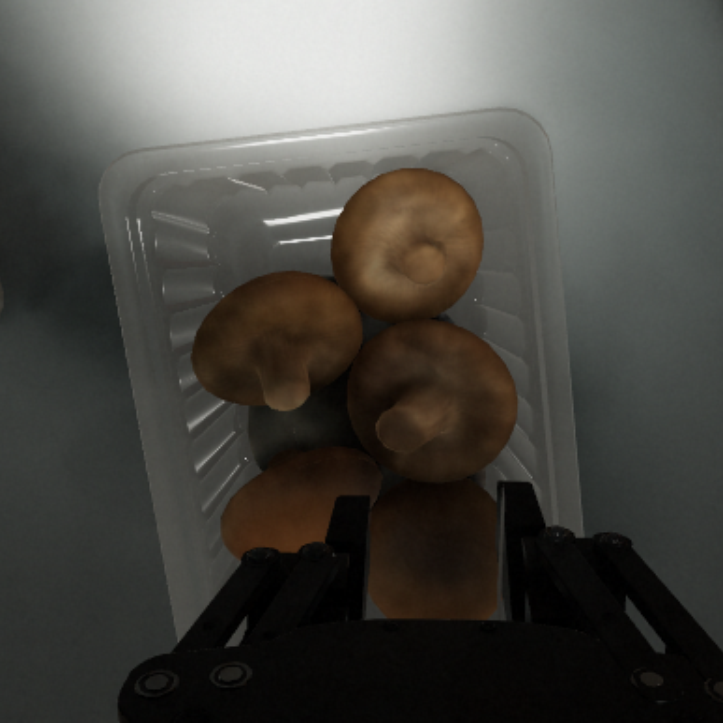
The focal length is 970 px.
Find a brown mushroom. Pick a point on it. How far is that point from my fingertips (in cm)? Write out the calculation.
Where the fingertips would meet: at (433, 524), depth ≈ 20.8 cm
Brown mushroom: at (454, 387), depth ≈ 27.9 cm
Ahead = object depth − fingertip depth = 27.9 − 20.8 = 7.1 cm
Right of the fingertips ≈ 0.7 cm
Down from the fingertips ≈ -1.9 cm
Straight-line distance = √(ahead² + right² + down²) = √(7.1² + 0.7² + (-1.9)²) = 7.4 cm
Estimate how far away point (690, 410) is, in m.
0.315
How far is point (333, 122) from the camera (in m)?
0.291
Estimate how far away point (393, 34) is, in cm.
28.7
